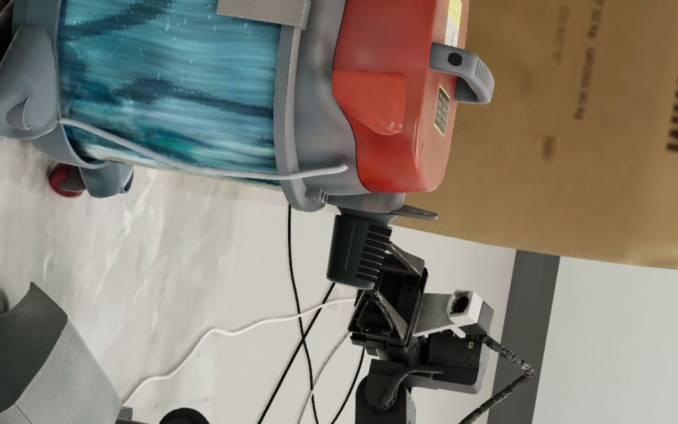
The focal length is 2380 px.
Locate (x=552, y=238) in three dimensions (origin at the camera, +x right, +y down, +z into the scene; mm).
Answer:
(318, 39, 3538)

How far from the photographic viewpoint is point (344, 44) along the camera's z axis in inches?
84.38

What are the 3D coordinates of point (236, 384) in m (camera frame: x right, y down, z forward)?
(-0.142, 0.237, 3.270)

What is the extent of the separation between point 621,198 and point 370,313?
1050mm

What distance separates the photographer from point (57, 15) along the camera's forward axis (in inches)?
85.91

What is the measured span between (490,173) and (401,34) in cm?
144.2

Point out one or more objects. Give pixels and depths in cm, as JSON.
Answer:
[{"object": "grey curved cord", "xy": [161, 158], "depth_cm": 221.4}]

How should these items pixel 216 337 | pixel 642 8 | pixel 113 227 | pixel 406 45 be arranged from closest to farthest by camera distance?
pixel 406 45, pixel 113 227, pixel 216 337, pixel 642 8

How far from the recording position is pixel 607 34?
11.524 ft

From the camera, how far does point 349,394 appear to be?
12.792 feet

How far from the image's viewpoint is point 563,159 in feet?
11.598

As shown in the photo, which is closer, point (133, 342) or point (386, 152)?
point (386, 152)

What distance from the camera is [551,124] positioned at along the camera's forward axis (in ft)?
11.632

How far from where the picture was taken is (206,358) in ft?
10.226

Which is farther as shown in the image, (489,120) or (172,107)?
(489,120)

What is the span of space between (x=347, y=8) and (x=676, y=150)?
144.0 centimetres

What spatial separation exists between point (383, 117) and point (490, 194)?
1.450 m

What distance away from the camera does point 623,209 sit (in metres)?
3.515
